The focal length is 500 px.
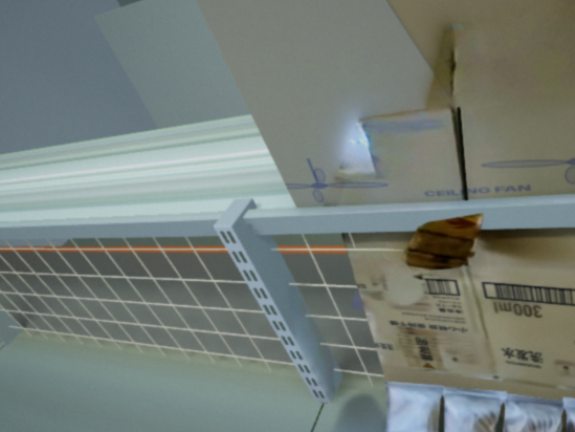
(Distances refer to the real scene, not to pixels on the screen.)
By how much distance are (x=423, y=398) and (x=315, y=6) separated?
1.687ft

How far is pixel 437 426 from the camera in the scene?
2.171 ft

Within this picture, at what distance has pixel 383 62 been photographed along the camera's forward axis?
418 millimetres

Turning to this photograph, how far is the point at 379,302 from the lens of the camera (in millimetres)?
635

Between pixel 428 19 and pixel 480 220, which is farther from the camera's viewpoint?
pixel 480 220

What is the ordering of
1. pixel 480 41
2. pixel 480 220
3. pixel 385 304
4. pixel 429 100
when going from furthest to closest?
pixel 385 304 → pixel 480 220 → pixel 429 100 → pixel 480 41

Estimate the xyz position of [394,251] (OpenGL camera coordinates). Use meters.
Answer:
(0.125, -0.041, -0.568)

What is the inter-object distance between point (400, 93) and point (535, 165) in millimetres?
134

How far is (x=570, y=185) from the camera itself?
16.48 inches

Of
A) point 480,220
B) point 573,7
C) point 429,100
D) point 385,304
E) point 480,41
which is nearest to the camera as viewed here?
point 573,7

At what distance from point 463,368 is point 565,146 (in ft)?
1.170

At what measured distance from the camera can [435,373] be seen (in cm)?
67.4

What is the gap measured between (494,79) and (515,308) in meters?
0.274

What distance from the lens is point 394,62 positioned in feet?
1.357

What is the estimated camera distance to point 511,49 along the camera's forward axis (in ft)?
1.209

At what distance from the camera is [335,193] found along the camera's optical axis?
0.541 m

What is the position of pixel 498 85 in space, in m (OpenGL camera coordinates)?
(0.171, 0.105, -0.390)

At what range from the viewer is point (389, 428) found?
0.706 m

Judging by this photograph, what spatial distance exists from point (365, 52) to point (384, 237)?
221 millimetres

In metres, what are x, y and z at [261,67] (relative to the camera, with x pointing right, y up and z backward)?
(-0.024, 0.141, -0.476)

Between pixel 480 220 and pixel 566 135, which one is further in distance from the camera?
pixel 480 220

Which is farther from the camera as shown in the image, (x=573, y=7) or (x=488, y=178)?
(x=488, y=178)

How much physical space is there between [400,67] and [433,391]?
17.49 inches
